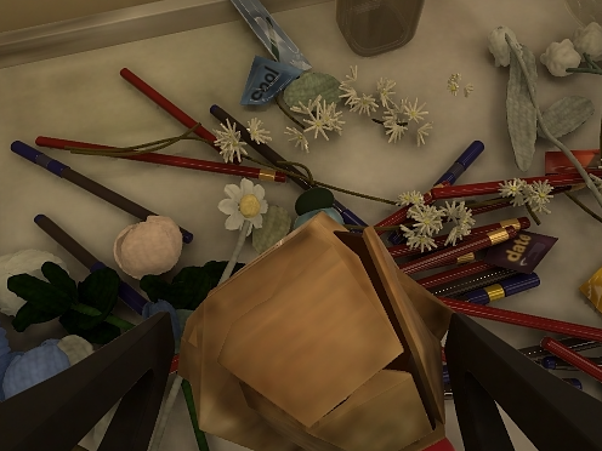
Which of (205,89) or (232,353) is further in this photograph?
(205,89)

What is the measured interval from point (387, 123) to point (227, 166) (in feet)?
0.374

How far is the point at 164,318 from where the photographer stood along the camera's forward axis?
0.109 metres

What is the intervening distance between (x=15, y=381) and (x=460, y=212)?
25.0 centimetres

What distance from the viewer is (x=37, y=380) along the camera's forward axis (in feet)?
0.676

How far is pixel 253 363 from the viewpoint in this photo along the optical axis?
3.42 inches

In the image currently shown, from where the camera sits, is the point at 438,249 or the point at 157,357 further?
the point at 438,249

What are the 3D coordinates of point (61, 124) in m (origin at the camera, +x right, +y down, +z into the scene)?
(-0.179, -0.076, 0.302)

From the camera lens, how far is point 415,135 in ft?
0.945

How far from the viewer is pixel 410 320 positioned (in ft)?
0.312

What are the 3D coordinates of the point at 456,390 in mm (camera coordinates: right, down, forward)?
(39, 42, 105)

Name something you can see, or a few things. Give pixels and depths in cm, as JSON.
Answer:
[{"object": "artificial flower", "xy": [34, 298], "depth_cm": 22.5}, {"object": "red stick", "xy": [444, 193], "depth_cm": 24.8}, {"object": "grey green leaf stem", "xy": [522, 58], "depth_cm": 28.6}, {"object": "brown faceted ball", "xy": [325, 375], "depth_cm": 8.5}]

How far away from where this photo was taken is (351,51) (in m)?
0.314

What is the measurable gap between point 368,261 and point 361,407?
33mm

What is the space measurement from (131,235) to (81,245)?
0.199ft

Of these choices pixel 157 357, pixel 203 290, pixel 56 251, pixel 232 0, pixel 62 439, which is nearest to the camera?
pixel 62 439

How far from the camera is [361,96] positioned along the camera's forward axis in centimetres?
30.0

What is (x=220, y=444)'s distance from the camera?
0.760 feet
